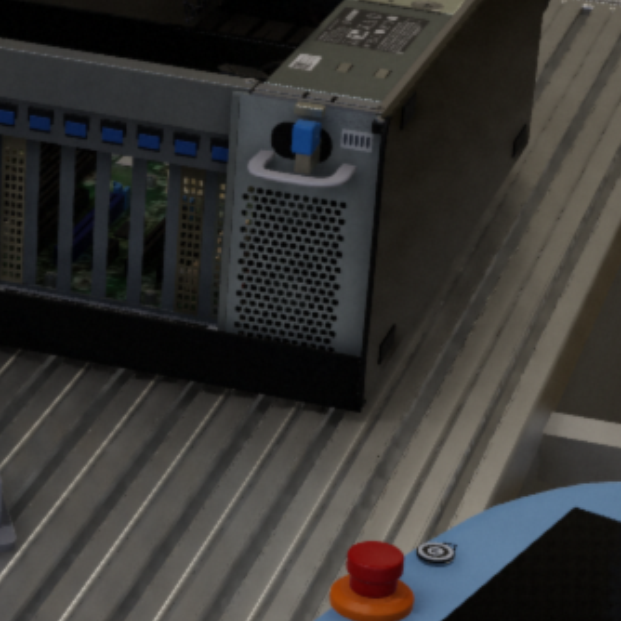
Prompt: Has pixel (594, 220) got more than 100 centimetres of space between it and the camera? (Y/N)
Response: Y

Prompt: In this picture, how far from the camera is pixel (162, 595)? No need to be exact. Write numbers in words.
Response: one hundred twenty-eight centimetres

Prompt: Tell me if pixel (270, 177) is nearer to the camera than 350 centimetres. (Y/N)
Response: Y

Prompt: How far does the camera sit from pixel (309, 101)? No need to be exact. Write numbers in words.
Response: one hundred forty-one centimetres

Prompt: Give me the direct distance from pixel (599, 374) to pixel (270, 32). No need to be exact. Write numbers in words.
Response: thirty-six centimetres

Prompt: At what distance from the camera does pixel (599, 374) appear? No need to be exact. Write numbers in words.
Response: one hundred ninety-five centimetres

Prompt: Work out how far pixel (270, 32) is from the camera's viewpoint. No need to be exact. Write numbers in words.
Response: one hundred seventy-nine centimetres

Prompt: Pixel (378, 274): more than 60 centimetres from the lens or not? (Y/N)
Response: Y

